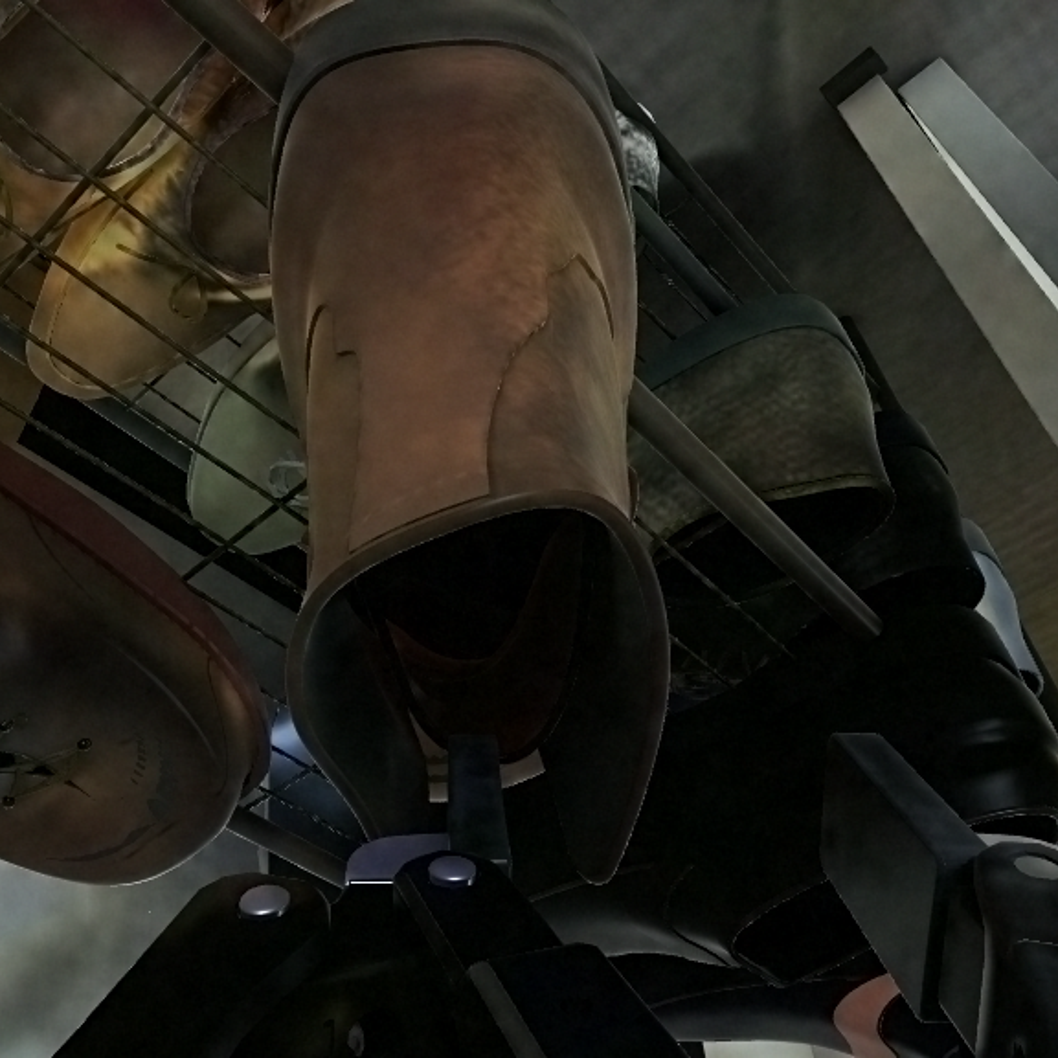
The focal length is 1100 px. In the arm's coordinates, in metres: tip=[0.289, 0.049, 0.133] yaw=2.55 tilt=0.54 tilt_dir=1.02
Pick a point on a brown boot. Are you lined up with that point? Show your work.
Brown boot: at (476, 157)
Where the gripper would land: (552, 254)
Offset right in the picture ≈ -0.023 m
Offset up in the picture ≈ 0.052 m
Picture right, in the arm's axes = (cos(yaw), sin(yaw)) = (cos(2.55), sin(2.55)) = (-0.830, 0.558)
Picture up, in the arm's axes = (-sin(yaw), cos(yaw)) = (-0.558, -0.830)
Move = offset right × picture right + offset up × picture up = -0.023 × (-0.830, 0.558) + 0.052 × (-0.558, -0.830) = (-0.010, -0.056) m
New position = tip + move = (0.289, 0.049) + (-0.010, -0.056) = (0.279, -0.007) m
Length of the move = √((-0.010)² + (-0.056)²) = 0.057 m
Lined up (within 0.02 m)? 0.057 ≥ 0.02, so no
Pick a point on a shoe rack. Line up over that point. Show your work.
Shoe rack: at (250, 57)
Where the gripper would land: (552, 254)
Offset right in the picture ≈ -0.074 m
Offset up in the picture ≈ 0.043 m
Picture right, in the arm's axes = (cos(yaw), sin(yaw)) = (cos(2.55), sin(2.55)) = (-0.830, 0.558)
Picture up, in the arm's axes = (-sin(yaw), cos(yaw)) = (-0.558, -0.830)
Move = offset right × picture right + offset up × picture up = -0.074 × (-0.830, 0.558) + 0.043 × (-0.558, -0.830) = (0.037, -0.077) m
New position = tip + move = (0.289, 0.049) + (0.037, -0.077) = (0.326, -0.028) m
Length of the move = √(0.037² + (-0.077)²) = 0.085 m
Lined up before moving (within 0.02 m)? 0.085 ≥ 0.02, so no
